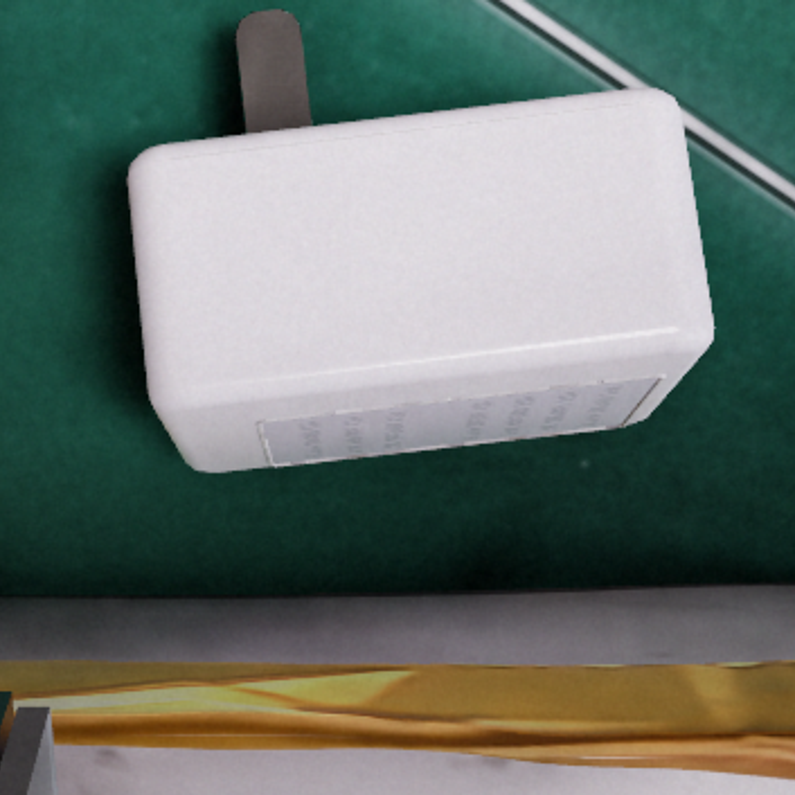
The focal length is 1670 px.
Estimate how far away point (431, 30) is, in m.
0.174
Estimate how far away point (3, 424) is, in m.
0.189
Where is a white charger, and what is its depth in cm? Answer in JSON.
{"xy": [320, 307], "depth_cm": 14.2}
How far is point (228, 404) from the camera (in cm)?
14.3
